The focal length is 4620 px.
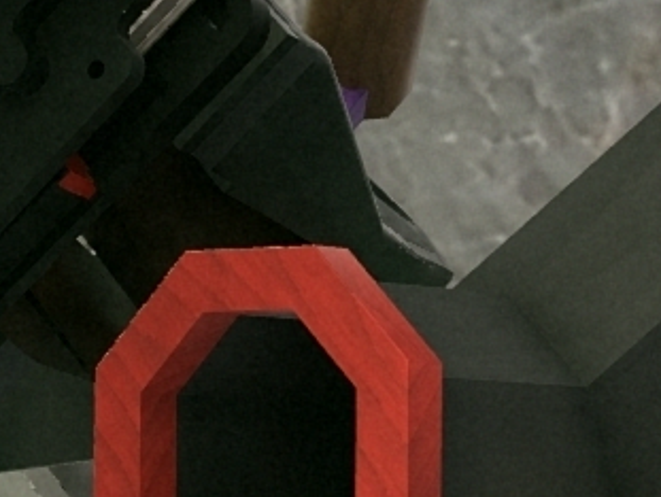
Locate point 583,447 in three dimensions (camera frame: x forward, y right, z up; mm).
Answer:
(576, 32, -25)

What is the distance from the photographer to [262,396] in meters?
0.58

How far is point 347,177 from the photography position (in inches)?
24.37

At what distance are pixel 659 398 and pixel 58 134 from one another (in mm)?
82

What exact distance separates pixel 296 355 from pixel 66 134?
40 millimetres

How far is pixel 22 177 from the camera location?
1.908 feet

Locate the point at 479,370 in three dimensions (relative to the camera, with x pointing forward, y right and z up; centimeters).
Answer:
(56.1, 1.8, -1.5)

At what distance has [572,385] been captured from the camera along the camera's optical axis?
57.5cm

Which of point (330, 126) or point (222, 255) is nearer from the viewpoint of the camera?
point (222, 255)

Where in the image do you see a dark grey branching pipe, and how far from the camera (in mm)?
(587, 438), 577 mm

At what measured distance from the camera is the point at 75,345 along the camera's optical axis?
0.62m

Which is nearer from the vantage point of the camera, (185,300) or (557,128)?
(185,300)

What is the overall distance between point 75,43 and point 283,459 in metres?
0.06

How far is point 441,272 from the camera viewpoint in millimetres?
654

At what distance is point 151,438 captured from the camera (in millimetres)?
567

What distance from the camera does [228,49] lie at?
585 millimetres

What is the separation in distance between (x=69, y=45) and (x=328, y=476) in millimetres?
65
